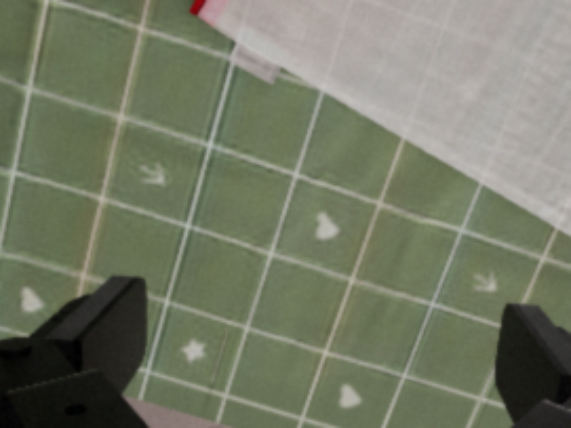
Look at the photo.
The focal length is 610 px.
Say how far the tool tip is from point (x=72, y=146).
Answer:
Around 9.6 inches.
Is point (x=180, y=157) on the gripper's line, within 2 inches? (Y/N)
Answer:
N.
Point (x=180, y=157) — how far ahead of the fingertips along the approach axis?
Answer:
Around 7.7 inches.
